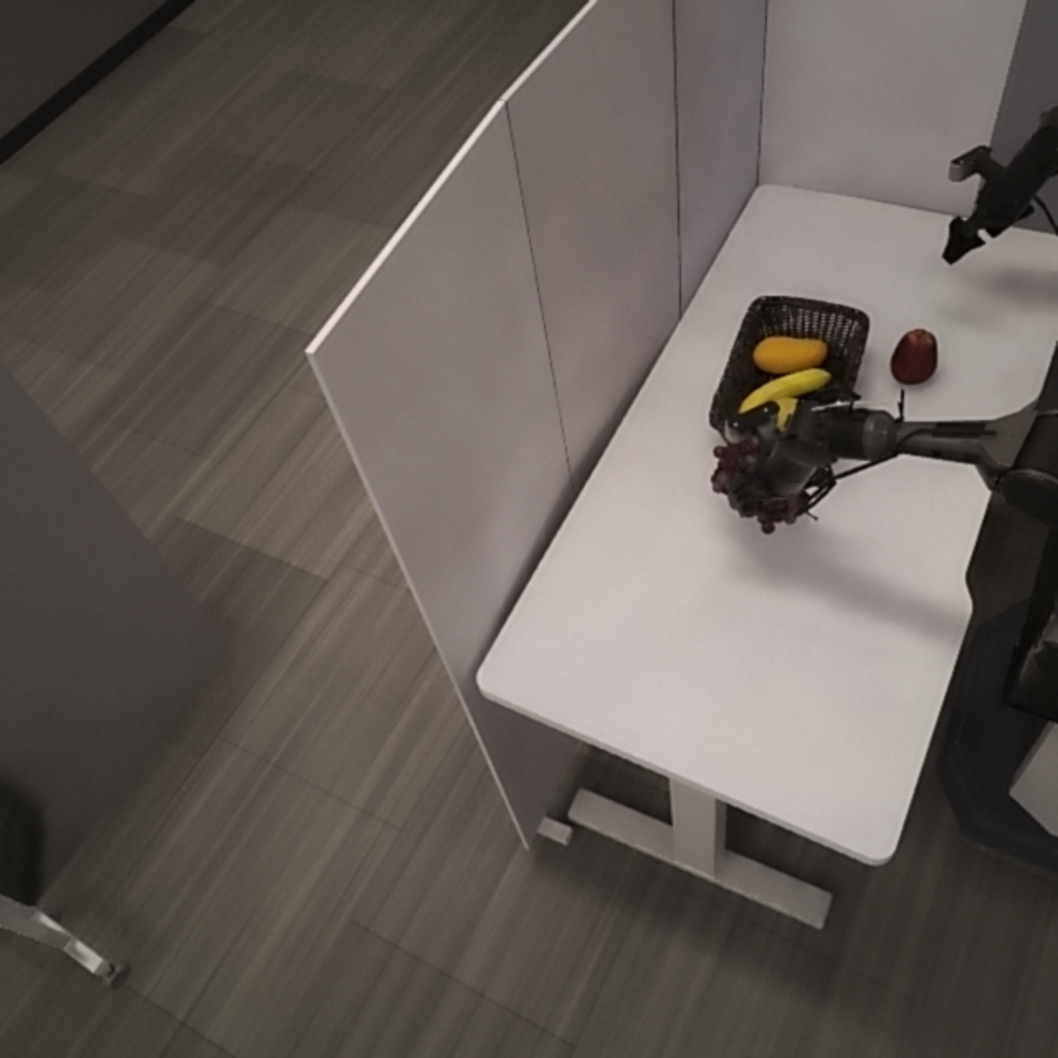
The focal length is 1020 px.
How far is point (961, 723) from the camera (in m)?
1.915
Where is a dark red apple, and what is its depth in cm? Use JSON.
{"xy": [913, 369], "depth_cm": 158.8}
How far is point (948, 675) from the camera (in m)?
1.341
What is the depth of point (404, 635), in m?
2.368
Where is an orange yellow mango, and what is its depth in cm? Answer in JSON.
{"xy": [794, 357], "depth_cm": 162.4}
